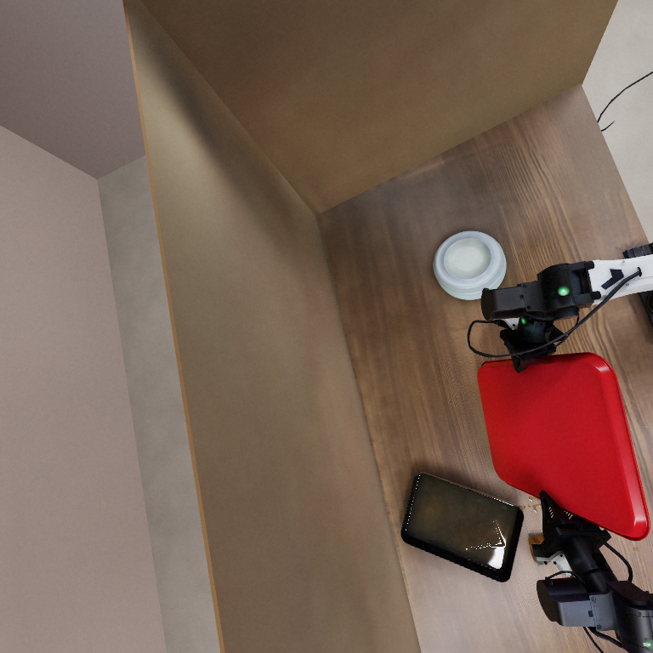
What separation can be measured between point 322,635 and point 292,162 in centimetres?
95.4

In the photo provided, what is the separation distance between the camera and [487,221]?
1.057m

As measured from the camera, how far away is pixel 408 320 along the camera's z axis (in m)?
1.089

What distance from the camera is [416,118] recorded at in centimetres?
95.0

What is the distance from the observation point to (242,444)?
0.478 meters

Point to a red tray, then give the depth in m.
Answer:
[580,424], 0.649 m

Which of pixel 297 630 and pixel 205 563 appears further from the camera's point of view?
pixel 205 563

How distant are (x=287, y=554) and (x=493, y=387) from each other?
0.619m

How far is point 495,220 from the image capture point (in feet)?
3.448

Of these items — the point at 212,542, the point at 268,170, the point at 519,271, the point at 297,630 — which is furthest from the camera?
the point at 519,271

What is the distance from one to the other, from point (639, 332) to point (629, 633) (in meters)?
0.657

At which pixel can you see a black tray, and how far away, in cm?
(434, 508), 99.9 cm

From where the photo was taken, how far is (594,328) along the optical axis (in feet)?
3.108

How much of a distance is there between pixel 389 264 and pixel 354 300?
152 millimetres

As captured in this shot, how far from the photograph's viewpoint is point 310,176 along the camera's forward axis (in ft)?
3.377

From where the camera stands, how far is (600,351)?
3.075 feet

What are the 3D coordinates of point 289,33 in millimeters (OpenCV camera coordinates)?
(-64, -508, 655)

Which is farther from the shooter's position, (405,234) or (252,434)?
(405,234)

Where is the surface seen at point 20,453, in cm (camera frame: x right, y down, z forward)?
(-131.8, 54.8, 163.0)
